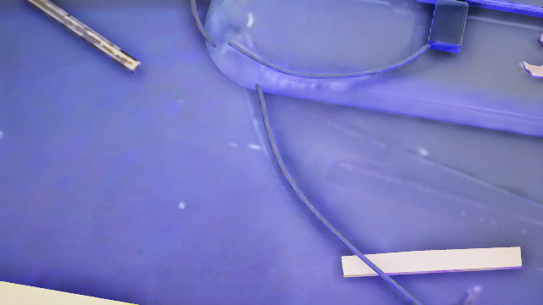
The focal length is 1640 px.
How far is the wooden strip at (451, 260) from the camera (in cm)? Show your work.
Physical size ~ 7.2 cm
Endpoints: (375, 264), (520, 257)
Apparent size = sqrt((520 - 375)**2 + (264 - 257)**2) = 145 px
Depth = focal length * physical size / apparent size = 1640 * 7.2 / 145 = 81.4 cm
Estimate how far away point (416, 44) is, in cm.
85.3
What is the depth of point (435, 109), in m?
0.846
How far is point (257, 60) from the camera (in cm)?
85.0
